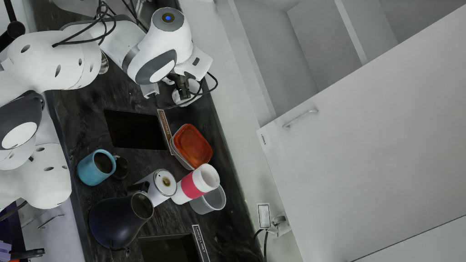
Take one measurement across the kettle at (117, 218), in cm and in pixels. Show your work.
Real size ~ 20.4 cm
Edge pixels: (102, 245), (139, 183)
Size in pixels = sqrt((139 - 102)**2 + (245 - 183)**2) = 72 px
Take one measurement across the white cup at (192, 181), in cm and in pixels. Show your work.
Real size ~ 8.2 cm
Edge pixels: (188, 173), (199, 196)
Size in pixels = sqrt((199 - 188)**2 + (196 - 173)**2) = 25 px
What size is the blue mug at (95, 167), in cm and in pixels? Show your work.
Real size ~ 11.5 cm
Edge pixels: (80, 179), (113, 155)
Size in pixels = sqrt((113 - 80)**2 + (179 - 155)**2) = 41 px
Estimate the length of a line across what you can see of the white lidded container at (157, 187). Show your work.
Real size ~ 9.1 cm
Edge pixels: (149, 174), (165, 200)
Size in pixels = sqrt((165 - 149)**2 + (200 - 174)**2) = 31 px
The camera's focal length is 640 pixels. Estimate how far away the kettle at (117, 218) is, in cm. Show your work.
Depth = focal length * real size / size in pixels = 640 * 20.4 / 72 = 181.3 cm
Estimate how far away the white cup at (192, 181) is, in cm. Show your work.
Depth = focal length * real size / size in pixels = 640 * 8.2 / 25 = 209.9 cm
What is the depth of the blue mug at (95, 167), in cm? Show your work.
Depth = focal length * real size / size in pixels = 640 * 11.5 / 41 = 179.5 cm
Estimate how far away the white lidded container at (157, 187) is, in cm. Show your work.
Depth = focal length * real size / size in pixels = 640 * 9.1 / 31 = 187.9 cm
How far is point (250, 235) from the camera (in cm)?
216.4
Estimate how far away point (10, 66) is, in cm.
110.4
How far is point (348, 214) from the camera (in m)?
1.583
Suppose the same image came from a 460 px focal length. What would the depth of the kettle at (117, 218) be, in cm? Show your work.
Depth = focal length * real size / size in pixels = 460 * 20.4 / 72 = 130.3 cm
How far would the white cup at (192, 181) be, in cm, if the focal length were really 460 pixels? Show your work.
Depth = focal length * real size / size in pixels = 460 * 8.2 / 25 = 150.9 cm
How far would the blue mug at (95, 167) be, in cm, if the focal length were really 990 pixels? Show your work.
Depth = focal length * real size / size in pixels = 990 * 11.5 / 41 = 277.7 cm
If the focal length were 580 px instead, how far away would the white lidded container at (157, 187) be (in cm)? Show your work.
Depth = focal length * real size / size in pixels = 580 * 9.1 / 31 = 170.3 cm
